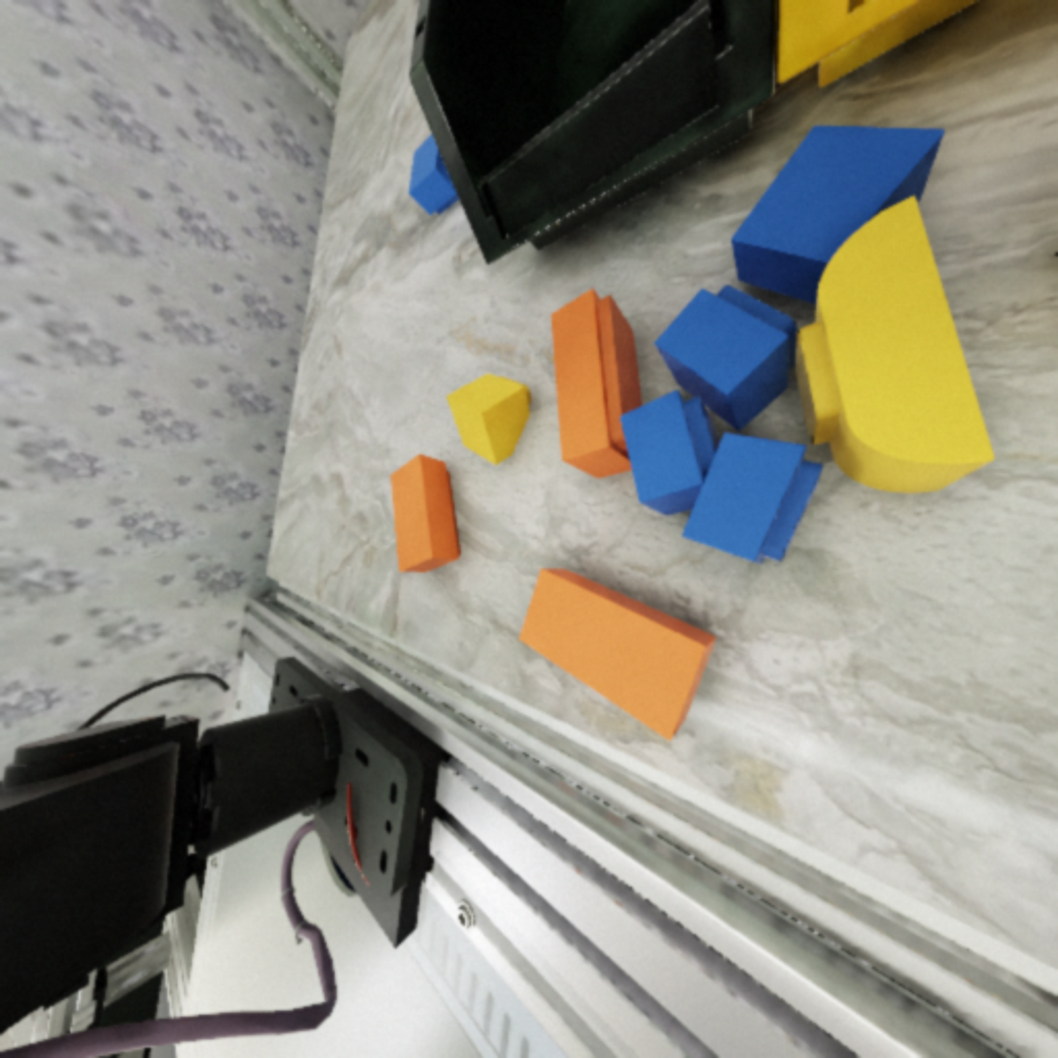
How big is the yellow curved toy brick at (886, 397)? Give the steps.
Real size ≈ 6.4 cm
Endpoints: (841, 248), (915, 491)
Size in the image = √((915 − 841)² + (491 − 248)²) = 254 px
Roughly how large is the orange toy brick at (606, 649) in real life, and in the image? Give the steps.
Real size ≈ 6.4 cm
Endpoints: (526, 613), (696, 689)
Size in the image = √((696 − 526)² + (689 − 613)²) = 186 px
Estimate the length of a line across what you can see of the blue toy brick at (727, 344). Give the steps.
Real size ≈ 4.2 cm
Endpoints: (685, 308), (782, 392)
Size in the image = √((782 − 685)² + (392 − 308)²) = 128 px
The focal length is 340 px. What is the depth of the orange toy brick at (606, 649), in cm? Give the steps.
Distance = focal length × real size ÷ size in the image = 340 × 6.4 ÷ 186 = 11.7 cm
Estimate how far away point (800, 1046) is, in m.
0.10
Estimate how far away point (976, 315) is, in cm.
9.1
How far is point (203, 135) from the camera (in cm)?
38.5
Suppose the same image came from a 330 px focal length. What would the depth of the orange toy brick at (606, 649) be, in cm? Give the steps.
Distance = focal length × real size ÷ size in the image = 330 × 6.4 ÷ 186 = 11.4 cm
